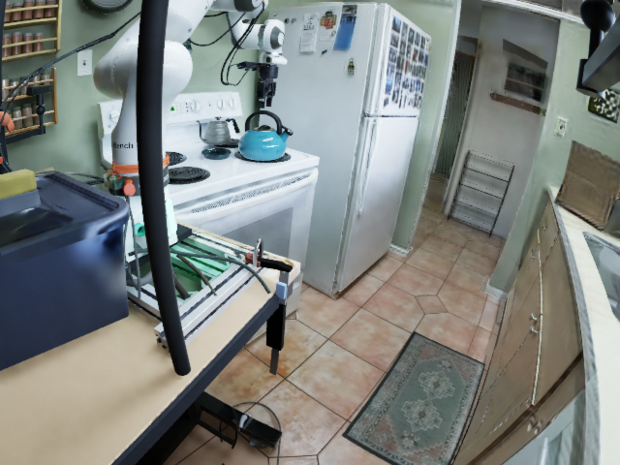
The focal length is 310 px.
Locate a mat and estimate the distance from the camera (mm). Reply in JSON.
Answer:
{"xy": [421, 420], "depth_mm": 1170}

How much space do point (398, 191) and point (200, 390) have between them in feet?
6.24

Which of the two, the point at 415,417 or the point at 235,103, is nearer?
the point at 415,417

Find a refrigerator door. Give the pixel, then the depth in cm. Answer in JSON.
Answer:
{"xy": [364, 235], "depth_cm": 182.9}

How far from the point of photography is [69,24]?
806mm

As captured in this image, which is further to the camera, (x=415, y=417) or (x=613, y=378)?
(x=415, y=417)

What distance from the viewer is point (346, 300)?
6.249 ft

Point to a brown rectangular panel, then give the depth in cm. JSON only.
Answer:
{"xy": [588, 202], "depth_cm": 102.3}

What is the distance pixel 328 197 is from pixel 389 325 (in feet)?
2.69

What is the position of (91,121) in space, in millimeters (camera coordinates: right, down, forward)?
(-960, -488, 1090)

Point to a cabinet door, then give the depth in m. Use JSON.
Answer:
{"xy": [512, 402], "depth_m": 0.696}

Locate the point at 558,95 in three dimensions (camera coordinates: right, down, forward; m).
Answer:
(1.543, -0.851, 1.391)

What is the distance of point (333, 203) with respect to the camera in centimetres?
167.1

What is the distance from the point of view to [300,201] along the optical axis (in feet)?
4.53

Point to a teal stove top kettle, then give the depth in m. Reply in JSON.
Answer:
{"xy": [268, 140], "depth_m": 1.156}

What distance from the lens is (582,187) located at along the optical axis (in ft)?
3.44

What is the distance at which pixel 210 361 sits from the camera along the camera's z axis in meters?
0.41

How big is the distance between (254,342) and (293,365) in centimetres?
24.1

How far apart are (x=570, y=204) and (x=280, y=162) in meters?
1.36

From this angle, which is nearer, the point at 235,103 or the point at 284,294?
the point at 284,294

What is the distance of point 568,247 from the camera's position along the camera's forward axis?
2.652 feet

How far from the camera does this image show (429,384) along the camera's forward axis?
1360mm
